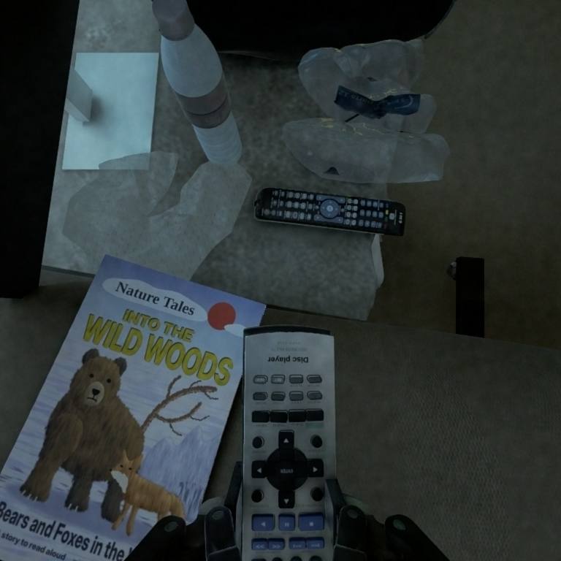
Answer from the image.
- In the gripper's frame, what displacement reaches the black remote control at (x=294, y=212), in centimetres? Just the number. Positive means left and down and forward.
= [-1.7, -22.8, 18.0]
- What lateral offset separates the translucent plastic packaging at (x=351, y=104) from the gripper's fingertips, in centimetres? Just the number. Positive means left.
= -9.3
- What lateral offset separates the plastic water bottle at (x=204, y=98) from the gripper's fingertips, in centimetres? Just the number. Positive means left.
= 7.8
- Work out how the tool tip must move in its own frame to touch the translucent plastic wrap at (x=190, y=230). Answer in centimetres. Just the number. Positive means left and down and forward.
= [13.1, -20.8, 20.0]
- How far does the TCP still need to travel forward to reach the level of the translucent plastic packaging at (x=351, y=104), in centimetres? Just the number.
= 16.4
